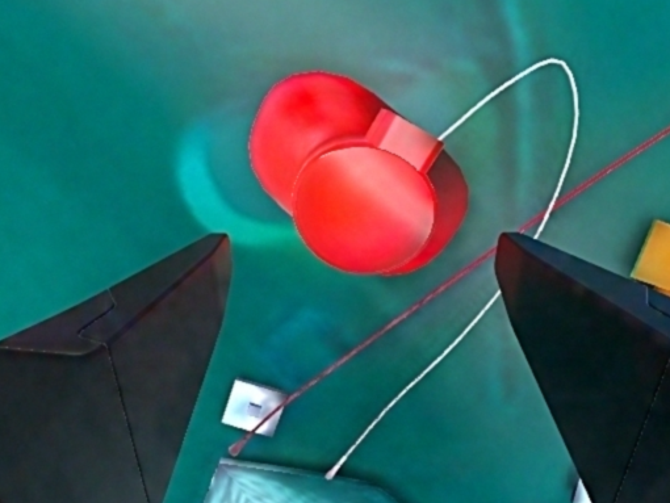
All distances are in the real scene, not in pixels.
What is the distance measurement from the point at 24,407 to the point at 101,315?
0.073 ft

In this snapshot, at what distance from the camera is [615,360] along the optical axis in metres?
0.073

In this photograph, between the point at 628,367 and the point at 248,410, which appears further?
the point at 248,410

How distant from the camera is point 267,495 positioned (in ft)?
0.679

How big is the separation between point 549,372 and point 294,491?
0.149 m

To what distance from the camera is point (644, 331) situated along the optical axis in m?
0.067

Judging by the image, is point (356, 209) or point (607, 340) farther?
point (356, 209)

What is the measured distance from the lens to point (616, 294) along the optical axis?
0.076m

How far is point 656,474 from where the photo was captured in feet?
0.222

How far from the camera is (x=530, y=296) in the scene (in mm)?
96

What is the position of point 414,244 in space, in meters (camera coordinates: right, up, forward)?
(0.022, 0.003, 0.136)

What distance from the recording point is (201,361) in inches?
3.71

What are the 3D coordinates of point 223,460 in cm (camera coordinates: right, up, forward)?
(-4.7, -8.7, 20.8)

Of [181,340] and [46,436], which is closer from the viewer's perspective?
[46,436]

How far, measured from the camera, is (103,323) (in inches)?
2.63

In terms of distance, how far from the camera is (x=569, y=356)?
85mm

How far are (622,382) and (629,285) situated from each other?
0.65 inches

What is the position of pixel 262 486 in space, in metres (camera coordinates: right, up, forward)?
(-0.031, -0.097, 0.207)

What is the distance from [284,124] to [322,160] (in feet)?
0.113

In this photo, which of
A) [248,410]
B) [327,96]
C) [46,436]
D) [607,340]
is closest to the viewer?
[46,436]

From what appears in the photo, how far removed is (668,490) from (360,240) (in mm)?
86

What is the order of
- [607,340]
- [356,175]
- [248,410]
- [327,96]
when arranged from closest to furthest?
[607,340], [356,175], [327,96], [248,410]
